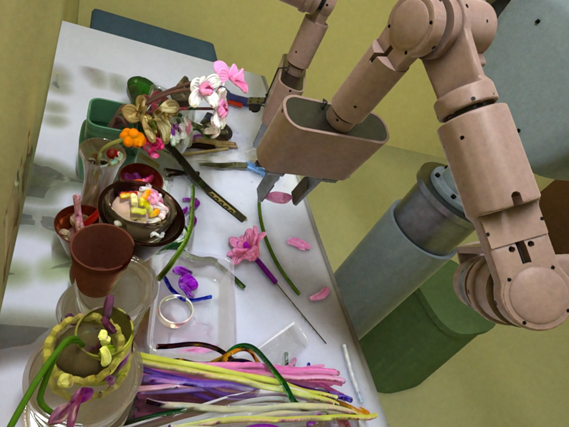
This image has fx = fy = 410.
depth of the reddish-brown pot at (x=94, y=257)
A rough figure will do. approx. 43 centimetres
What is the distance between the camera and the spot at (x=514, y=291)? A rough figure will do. approx. 37 centimetres
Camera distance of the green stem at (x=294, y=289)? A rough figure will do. approx. 75 centimetres
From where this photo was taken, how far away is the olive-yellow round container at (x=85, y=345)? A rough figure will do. approx. 33 centimetres
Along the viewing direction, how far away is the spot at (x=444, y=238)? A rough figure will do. approx. 83 centimetres
